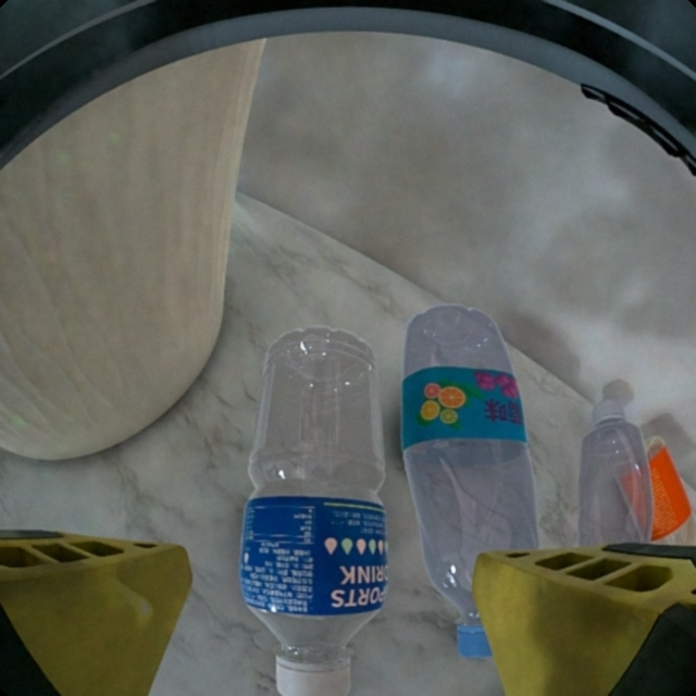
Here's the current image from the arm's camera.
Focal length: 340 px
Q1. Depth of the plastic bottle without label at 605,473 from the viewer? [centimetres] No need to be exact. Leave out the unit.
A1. 18

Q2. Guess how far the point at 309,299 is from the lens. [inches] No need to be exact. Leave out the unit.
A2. 10

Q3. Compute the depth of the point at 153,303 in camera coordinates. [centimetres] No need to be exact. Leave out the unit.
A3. 11

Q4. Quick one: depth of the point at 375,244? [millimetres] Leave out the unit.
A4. 302

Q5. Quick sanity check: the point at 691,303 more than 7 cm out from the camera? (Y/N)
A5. Y.

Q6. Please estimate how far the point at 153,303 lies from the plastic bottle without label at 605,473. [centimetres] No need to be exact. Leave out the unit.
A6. 29

